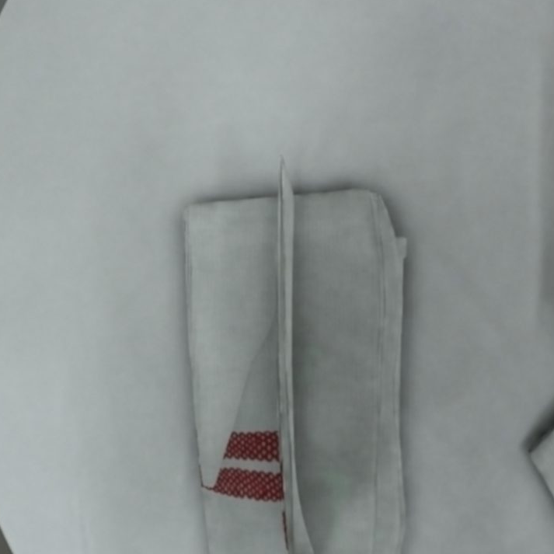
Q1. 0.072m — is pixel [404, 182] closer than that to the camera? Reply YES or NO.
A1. NO.

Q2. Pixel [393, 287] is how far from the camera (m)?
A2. Around 0.153m.

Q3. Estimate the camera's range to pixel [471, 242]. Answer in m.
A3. Around 0.155m.

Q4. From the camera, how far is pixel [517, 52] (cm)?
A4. Around 15.3cm.

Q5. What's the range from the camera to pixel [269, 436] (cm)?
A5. Around 15.6cm.

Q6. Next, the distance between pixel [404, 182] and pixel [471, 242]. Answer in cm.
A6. Around 3.2cm.

